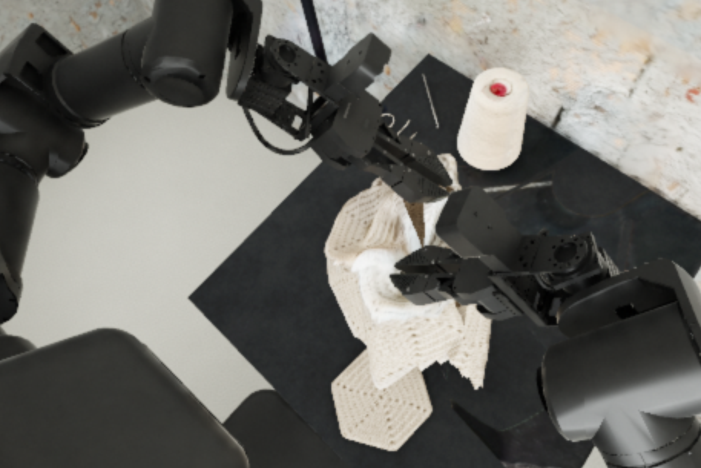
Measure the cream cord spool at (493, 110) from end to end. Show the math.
Physical size: about 18.6 cm
Edge pixels: (485, 169), (500, 67)
Size in the image = sqrt((500 - 485)^2 + (169 - 67)^2) = 103 px
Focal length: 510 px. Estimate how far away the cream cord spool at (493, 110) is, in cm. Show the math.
Distance from the camera = focal length * physical size / size in the image = 510 * 18.6 / 103 = 92.1 cm
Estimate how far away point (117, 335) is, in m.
0.320
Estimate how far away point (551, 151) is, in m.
1.035
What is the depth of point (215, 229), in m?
1.827
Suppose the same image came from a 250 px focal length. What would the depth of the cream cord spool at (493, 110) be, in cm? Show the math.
Distance from the camera = focal length * physical size / size in the image = 250 * 18.6 / 103 = 45.1 cm
